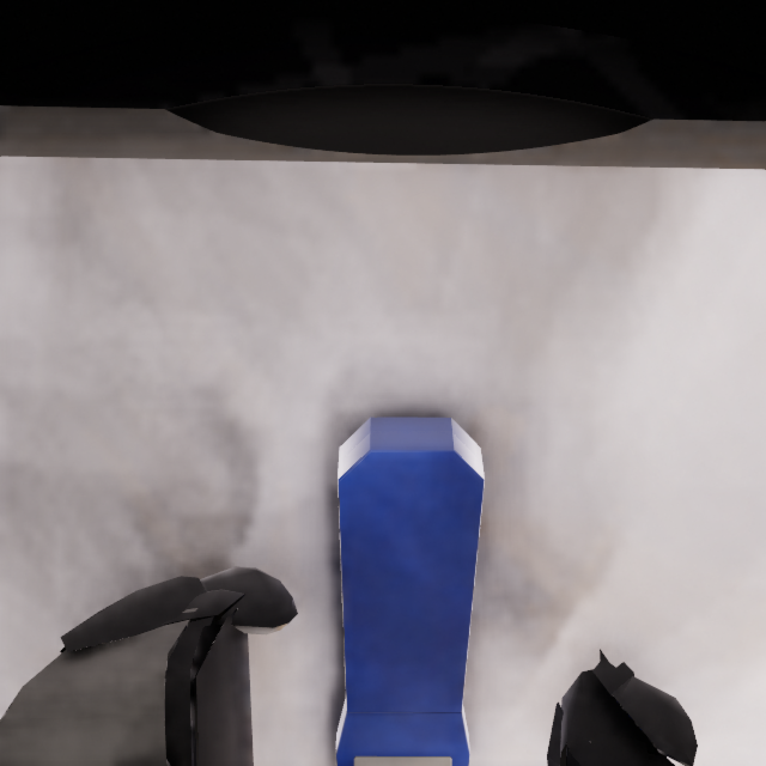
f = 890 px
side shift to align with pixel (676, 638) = 0.041 m to the right
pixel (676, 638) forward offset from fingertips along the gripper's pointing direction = 0.006 m
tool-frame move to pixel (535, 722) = 0.021 m to the right / 0.009 m down / 0.014 m forward
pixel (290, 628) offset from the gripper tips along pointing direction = 0.005 m
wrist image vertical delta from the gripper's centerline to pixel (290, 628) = 0.012 m up
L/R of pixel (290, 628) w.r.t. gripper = Left
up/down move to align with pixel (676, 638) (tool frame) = 0.010 m up
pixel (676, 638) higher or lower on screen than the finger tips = Higher
